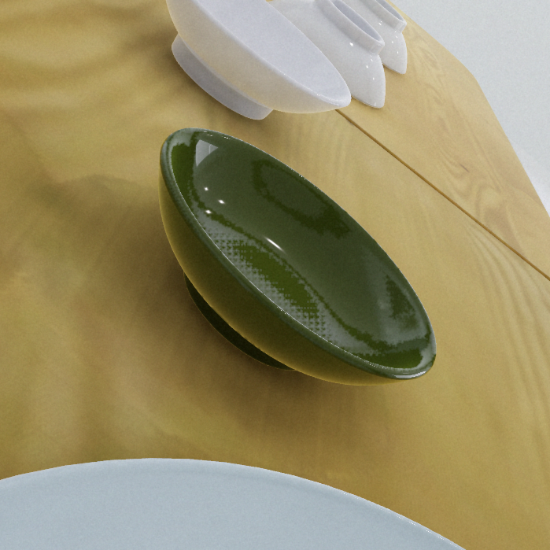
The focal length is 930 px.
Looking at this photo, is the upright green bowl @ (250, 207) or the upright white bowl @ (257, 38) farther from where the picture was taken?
The upright white bowl.
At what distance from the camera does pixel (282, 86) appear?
34.4 cm.
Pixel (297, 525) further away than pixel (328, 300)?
No.
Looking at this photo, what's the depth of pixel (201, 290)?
21.5 cm.
